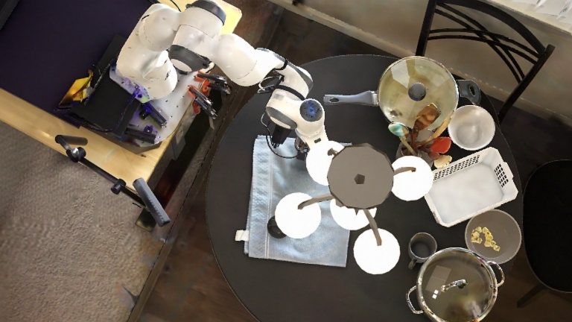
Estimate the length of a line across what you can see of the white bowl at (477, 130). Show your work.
Physical span ≈ 15.1 cm
Edge pixels: (463, 148), (480, 107)
Span in pixels = √((480 − 463)² + (148 − 107)²) = 44 px
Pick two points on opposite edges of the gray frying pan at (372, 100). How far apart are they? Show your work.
Physical span ≈ 18.6 cm
Edge pixels: (323, 98), (376, 98)
Span in pixels = 376 − 323 = 53 px
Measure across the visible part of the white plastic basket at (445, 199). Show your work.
Physical span ≈ 29.9 cm
Edge pixels: (427, 204), (510, 170)
Span in pixels = √((510 − 427)² + (204 − 170)²) = 90 px
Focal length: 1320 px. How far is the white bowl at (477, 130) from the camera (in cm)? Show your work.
Distance = focal length × physical span ÷ span in pixels = 1320 × 15.1 ÷ 44 = 453.0 cm
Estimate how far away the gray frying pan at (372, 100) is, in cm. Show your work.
Distance = focal length × physical span ÷ span in pixels = 1320 × 18.6 ÷ 53 = 463.2 cm
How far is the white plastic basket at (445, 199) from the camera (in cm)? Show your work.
Distance = focal length × physical span ÷ span in pixels = 1320 × 29.9 ÷ 90 = 438.5 cm
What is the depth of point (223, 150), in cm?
447.1
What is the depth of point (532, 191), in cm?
475.0
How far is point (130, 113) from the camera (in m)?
4.347
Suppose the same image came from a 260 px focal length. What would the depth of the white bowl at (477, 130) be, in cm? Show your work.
Distance = focal length × physical span ÷ span in pixels = 260 × 15.1 ÷ 44 = 89.2 cm
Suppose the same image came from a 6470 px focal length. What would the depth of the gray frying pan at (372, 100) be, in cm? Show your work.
Distance = focal length × physical span ÷ span in pixels = 6470 × 18.6 ÷ 53 = 2270.6 cm
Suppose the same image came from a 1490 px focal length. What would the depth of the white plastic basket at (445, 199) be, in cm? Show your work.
Distance = focal length × physical span ÷ span in pixels = 1490 × 29.9 ÷ 90 = 495.0 cm
